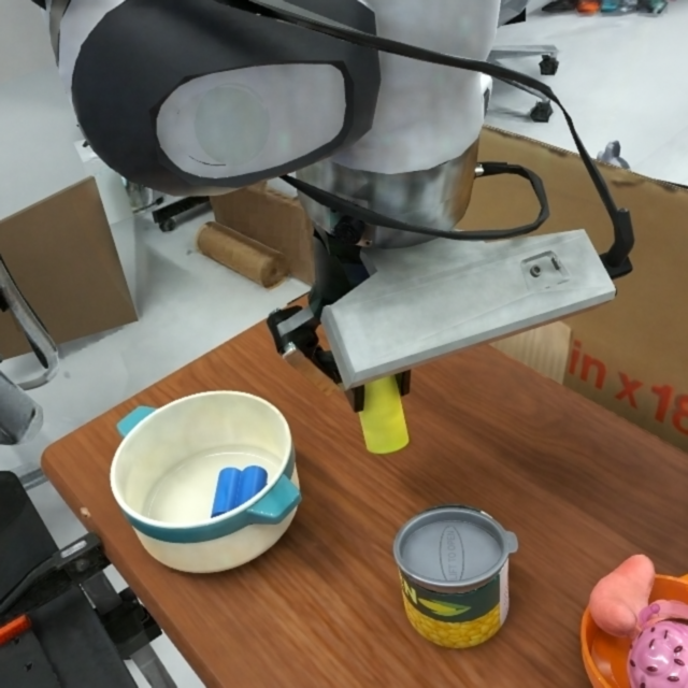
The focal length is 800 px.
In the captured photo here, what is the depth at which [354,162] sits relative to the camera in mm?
346

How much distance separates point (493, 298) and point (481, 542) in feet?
0.571

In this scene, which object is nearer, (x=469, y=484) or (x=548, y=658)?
(x=548, y=658)

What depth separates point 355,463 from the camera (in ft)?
1.980

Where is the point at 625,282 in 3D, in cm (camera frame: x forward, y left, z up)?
(59.5, -20.8, 4.6)

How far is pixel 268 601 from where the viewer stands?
1.708ft

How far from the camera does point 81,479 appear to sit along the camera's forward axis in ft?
2.064

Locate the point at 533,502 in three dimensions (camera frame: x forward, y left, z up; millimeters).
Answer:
(553, -131, -109)

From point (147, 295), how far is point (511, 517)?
1.802m

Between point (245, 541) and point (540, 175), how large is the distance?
1.153 feet

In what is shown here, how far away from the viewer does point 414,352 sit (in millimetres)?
351

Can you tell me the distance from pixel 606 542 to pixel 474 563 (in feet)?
0.386

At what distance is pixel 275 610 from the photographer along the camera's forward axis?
1.689 feet

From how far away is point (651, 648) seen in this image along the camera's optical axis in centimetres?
38.7

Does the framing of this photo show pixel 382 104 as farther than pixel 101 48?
Yes

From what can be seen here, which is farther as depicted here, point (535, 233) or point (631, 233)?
point (535, 233)

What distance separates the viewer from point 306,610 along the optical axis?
51.2cm
